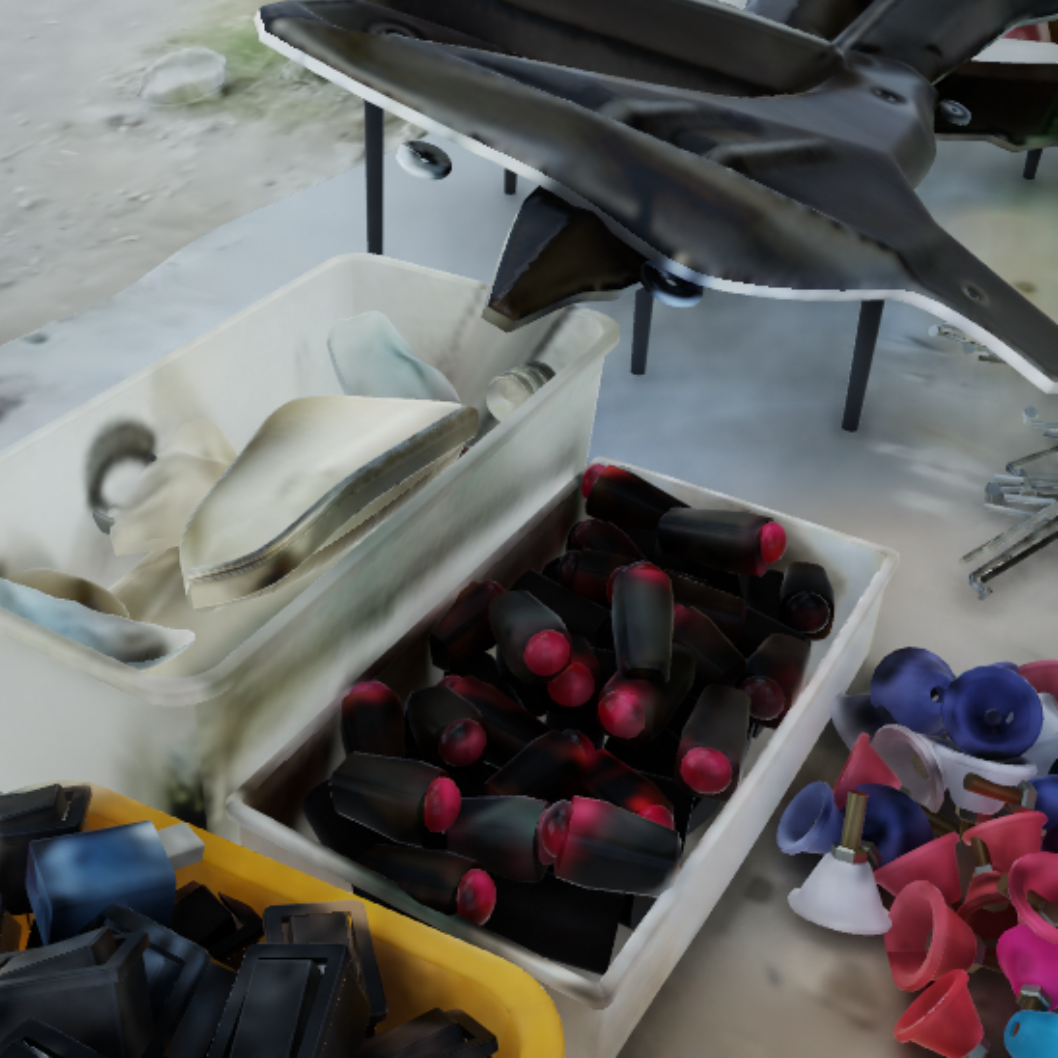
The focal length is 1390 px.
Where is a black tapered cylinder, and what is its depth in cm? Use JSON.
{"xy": [636, 584], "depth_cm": 37.9}
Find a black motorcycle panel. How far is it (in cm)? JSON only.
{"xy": [823, 165], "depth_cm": 53.9}
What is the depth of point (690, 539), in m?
0.423
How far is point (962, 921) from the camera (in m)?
0.339
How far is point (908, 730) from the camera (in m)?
0.382
